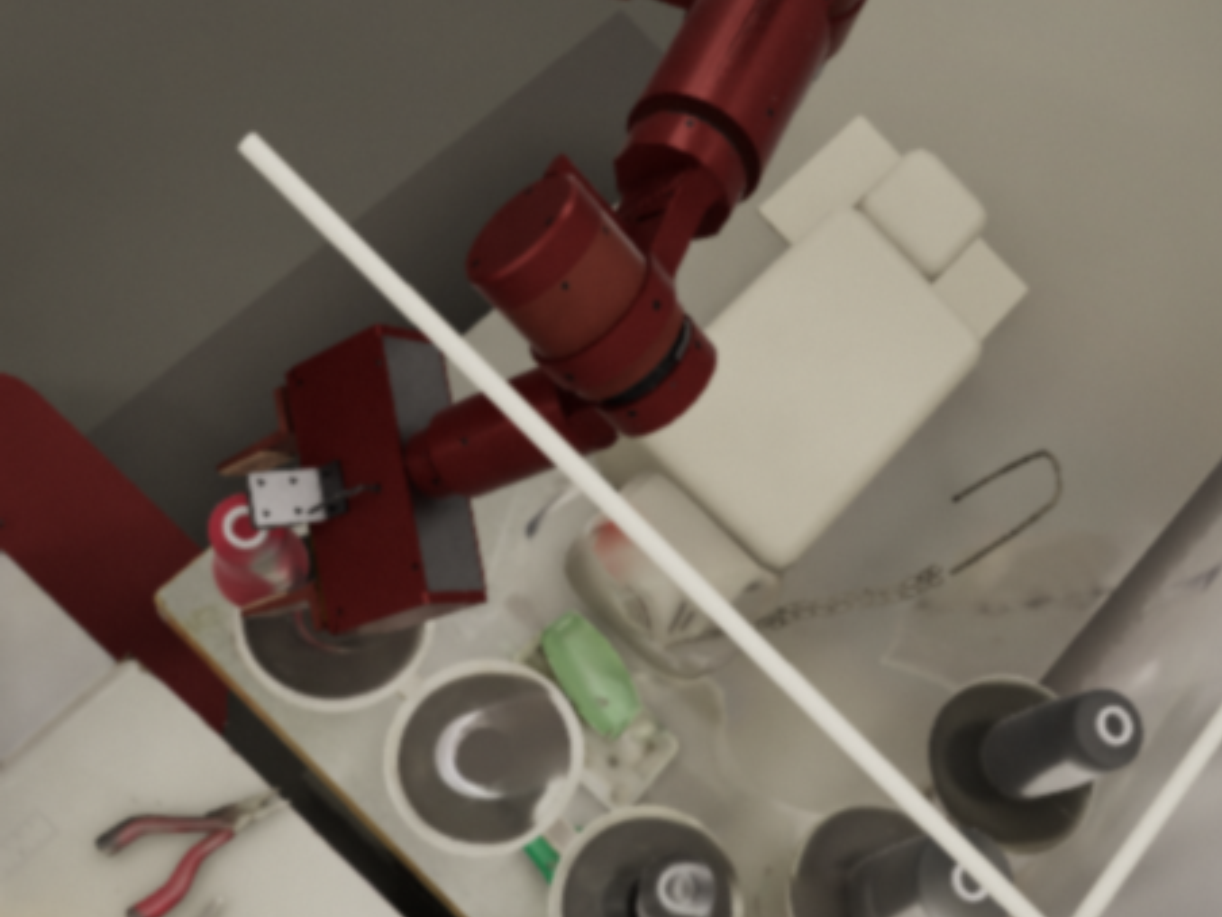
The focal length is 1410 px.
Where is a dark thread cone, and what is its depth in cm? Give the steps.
Location: (1034, 756)
Edges: (1050, 701), (1078, 787)
Span in pixels = sqrt((1078 - 1050)^2 + (787 - 701)^2) = 90 px
True span: about 5.6 cm
Distance = focal length * true span / span in pixels = 1410 * 5.6 / 90 = 87.7 cm
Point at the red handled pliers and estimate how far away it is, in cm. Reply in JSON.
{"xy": [166, 896], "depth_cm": 92.8}
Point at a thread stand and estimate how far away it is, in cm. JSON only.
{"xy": [471, 723], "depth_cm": 88.2}
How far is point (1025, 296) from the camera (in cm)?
128.2
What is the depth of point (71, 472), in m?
1.513
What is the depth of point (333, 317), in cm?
188.9
